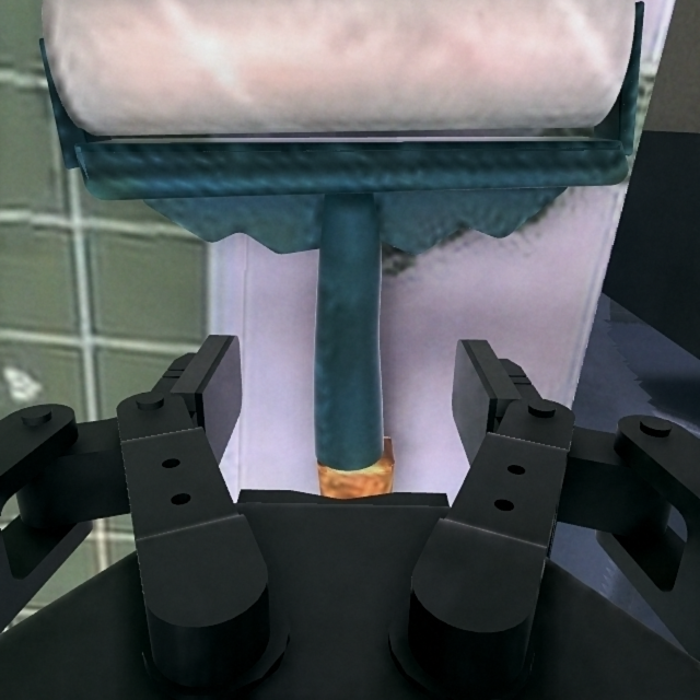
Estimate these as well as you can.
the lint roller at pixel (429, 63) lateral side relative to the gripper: Right
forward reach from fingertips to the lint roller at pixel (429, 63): 3.9 centimetres
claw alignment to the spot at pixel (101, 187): Left by 7.6 centimetres, then up by 4.2 centimetres
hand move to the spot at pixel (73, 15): Left by 7.3 centimetres, then up by 8.7 centimetres, then forward by 3.9 centimetres
